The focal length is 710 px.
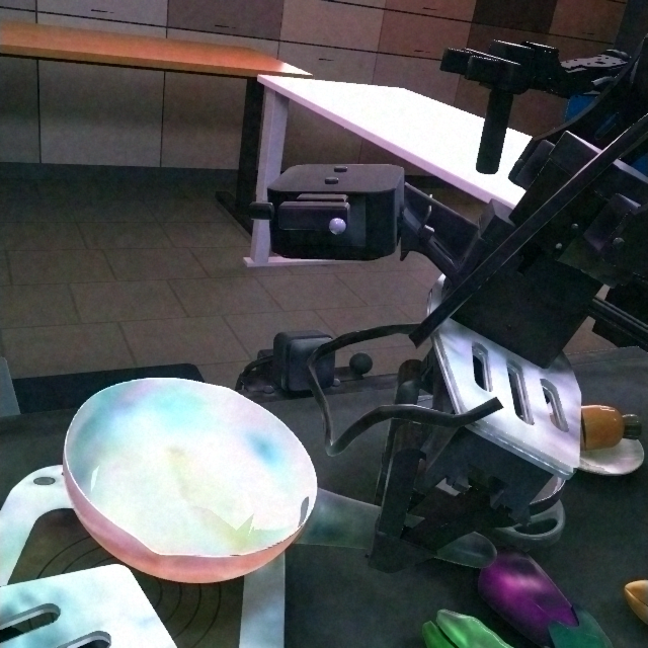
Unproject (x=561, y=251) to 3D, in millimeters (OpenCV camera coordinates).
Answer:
(79, -24, 234)

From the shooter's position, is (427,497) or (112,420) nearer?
(112,420)

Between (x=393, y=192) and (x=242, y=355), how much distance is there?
1.965 metres

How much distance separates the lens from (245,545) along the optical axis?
32.4 centimetres

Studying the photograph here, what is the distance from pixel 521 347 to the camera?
0.880ft

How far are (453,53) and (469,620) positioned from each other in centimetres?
62.0

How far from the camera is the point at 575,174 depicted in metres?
0.224

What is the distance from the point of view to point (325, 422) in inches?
9.95

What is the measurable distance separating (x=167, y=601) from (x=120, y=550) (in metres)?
0.081

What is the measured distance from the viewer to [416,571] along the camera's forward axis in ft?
1.415

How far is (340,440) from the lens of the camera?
0.216 m

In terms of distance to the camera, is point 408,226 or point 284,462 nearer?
point 408,226

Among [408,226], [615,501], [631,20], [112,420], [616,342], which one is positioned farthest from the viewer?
[631,20]

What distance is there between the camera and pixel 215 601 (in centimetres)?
34.7

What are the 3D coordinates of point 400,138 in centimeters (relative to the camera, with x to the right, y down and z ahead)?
(20.6, -50.1, 190.7)

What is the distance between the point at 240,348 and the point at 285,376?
1.663 m

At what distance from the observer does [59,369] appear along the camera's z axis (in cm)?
196.9
